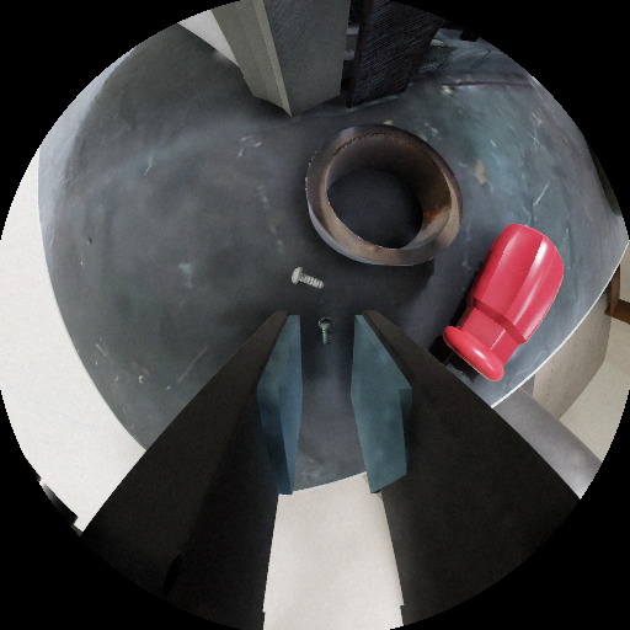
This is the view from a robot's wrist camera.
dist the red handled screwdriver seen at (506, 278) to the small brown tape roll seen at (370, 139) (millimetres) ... 53
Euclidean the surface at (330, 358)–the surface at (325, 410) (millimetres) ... 23
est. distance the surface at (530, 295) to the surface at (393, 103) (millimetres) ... 78
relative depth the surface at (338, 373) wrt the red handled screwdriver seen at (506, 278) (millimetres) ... 30
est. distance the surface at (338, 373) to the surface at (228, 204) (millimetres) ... 69
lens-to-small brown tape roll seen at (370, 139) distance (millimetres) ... 41
